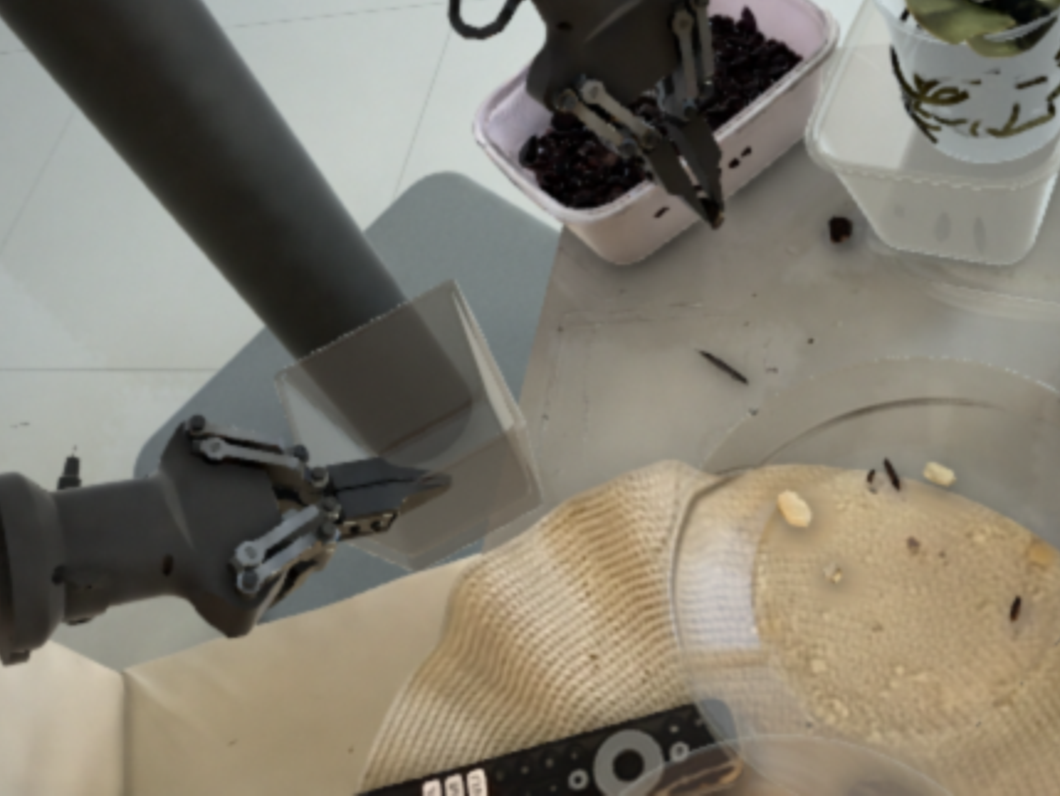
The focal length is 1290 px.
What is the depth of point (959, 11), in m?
0.636
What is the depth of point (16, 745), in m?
0.967
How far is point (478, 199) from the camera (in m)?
1.619
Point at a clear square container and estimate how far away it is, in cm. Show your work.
Pixel: (359, 406)
Endpoints: (358, 329), (470, 543)
Size in the image = √((470 - 358)² + (543 - 329)²) = 242 px
Real size ≈ 12.1 cm
Distance = focal length × real size / size in the image = 1290 × 12.1 / 242 = 64.5 cm
